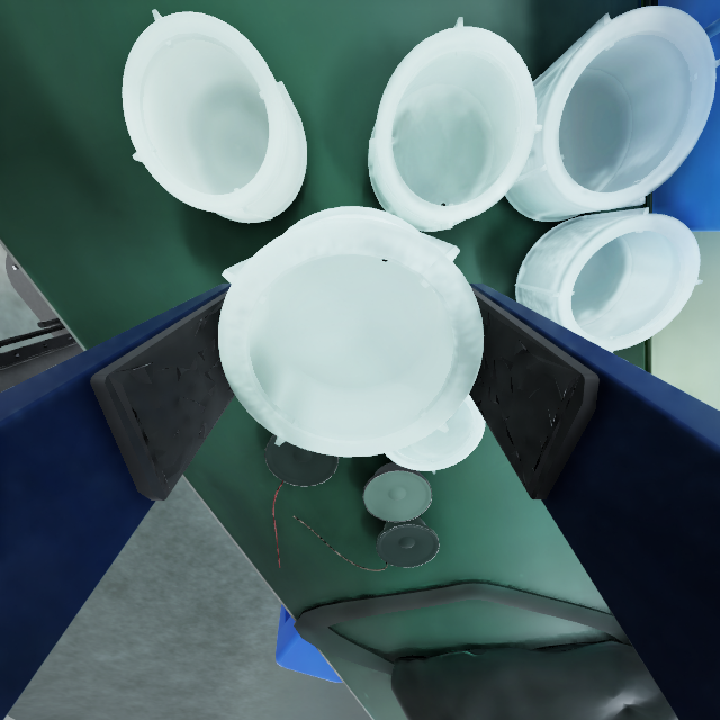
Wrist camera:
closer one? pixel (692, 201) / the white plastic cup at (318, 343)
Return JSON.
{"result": "white plastic cup at (318, 343)"}
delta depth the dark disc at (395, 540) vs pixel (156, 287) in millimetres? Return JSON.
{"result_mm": 58}
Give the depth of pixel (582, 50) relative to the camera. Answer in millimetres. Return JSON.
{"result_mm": 103}
